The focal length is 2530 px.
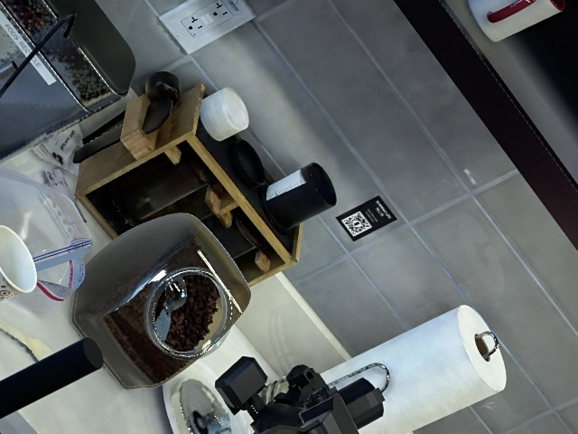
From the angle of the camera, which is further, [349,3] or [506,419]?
[506,419]

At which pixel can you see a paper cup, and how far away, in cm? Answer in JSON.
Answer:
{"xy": [6, 268], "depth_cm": 304.1}

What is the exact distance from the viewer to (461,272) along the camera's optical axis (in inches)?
145.14

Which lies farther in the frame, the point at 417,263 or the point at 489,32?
the point at 417,263

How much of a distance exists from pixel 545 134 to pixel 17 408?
3.402 feet

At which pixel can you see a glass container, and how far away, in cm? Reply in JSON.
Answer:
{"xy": [130, 286], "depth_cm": 324.5}

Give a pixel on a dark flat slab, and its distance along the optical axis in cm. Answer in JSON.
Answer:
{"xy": [162, 114], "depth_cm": 341.1}

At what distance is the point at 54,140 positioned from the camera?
3458 millimetres

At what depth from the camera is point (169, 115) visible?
3401 mm

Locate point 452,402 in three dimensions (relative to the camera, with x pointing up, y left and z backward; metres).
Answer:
(-0.264, -0.233, -3.600)

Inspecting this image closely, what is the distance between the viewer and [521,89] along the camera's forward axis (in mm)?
3161

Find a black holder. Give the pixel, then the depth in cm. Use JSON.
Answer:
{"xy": [317, 196], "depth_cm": 348.0}

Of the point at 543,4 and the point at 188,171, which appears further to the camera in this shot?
the point at 188,171

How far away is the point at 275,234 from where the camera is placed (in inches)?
137.87

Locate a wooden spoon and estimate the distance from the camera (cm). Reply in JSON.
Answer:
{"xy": [43, 349], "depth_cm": 319.2}

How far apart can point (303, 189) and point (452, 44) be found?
0.491m

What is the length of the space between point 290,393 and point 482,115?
46.6 centimetres

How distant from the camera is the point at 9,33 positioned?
10.390 ft

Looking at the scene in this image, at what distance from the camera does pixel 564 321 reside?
12.233 feet

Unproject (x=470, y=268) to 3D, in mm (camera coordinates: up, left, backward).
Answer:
(-75, -264, -3682)

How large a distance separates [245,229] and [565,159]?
519 millimetres

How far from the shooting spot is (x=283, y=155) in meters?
3.584
